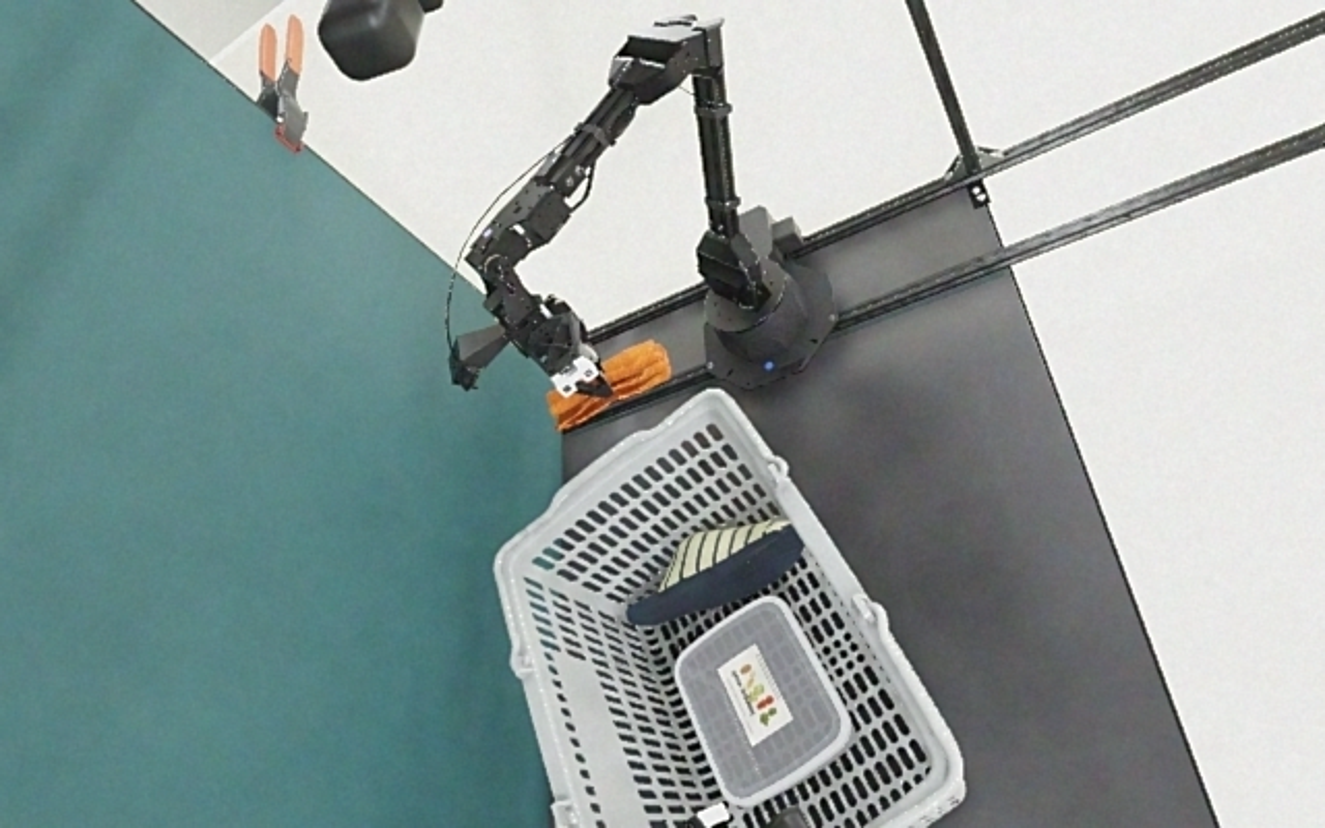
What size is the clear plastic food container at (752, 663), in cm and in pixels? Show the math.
Physical size ≈ 18.7 cm
Edge pixels: (716, 626), (801, 782)
Size in pixels = sqrt((801 - 716)^2 + (782 - 626)^2) = 178 px
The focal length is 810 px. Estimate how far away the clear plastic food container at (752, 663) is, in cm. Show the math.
Distance from the camera = focal length * physical size / size in pixels = 810 * 18.7 / 178 = 85.1 cm
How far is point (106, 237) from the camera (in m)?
0.775
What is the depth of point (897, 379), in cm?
104.8
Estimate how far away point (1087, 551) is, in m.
0.833
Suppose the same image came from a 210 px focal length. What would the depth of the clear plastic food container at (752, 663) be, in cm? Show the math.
Distance from the camera = focal length * physical size / size in pixels = 210 * 18.7 / 178 = 22.1 cm
